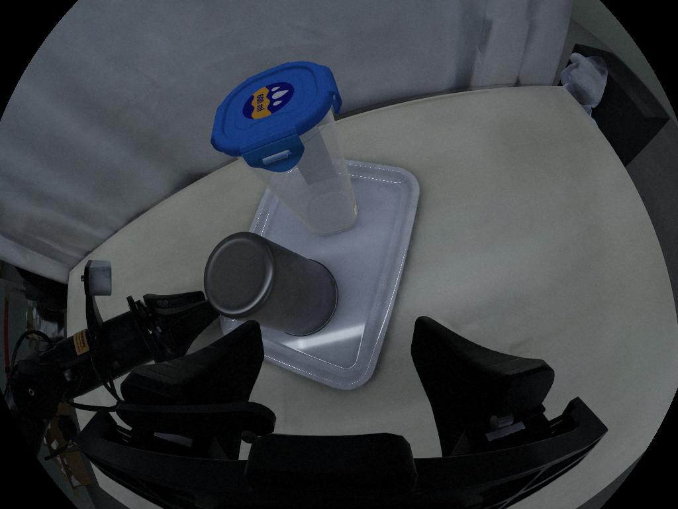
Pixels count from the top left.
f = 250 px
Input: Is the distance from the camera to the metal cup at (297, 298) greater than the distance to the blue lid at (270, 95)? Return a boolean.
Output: true
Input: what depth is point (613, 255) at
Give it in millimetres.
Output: Roughly 194 mm from the viewpoint.
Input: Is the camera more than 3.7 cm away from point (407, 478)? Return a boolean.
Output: false
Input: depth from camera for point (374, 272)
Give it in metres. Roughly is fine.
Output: I'd estimate 0.26 m.
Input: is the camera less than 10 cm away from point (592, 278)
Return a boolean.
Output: false
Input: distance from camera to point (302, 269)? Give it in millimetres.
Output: Somewhere near 195 mm.
